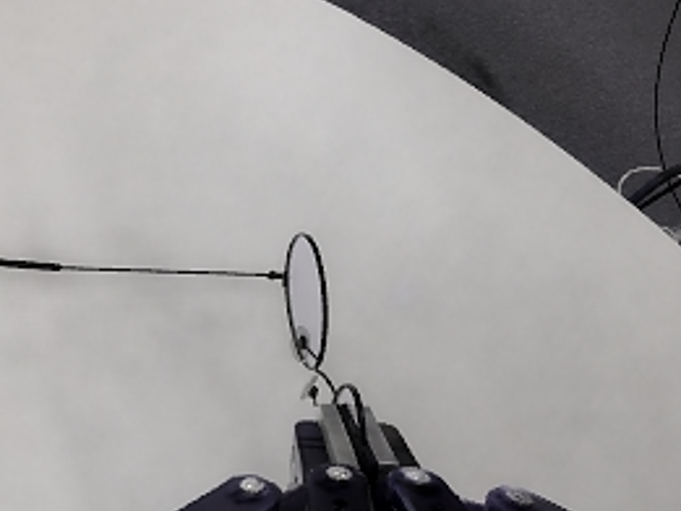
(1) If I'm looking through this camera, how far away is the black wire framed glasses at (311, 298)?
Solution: 20.4 centimeters
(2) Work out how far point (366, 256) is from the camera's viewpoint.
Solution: 29.8 centimeters
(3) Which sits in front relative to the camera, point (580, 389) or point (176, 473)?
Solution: point (176, 473)
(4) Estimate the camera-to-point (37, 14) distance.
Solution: 29.1 centimeters
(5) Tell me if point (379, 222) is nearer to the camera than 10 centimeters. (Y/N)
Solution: N
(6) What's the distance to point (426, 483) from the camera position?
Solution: 12.0 centimeters
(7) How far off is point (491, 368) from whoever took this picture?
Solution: 29.4 centimeters
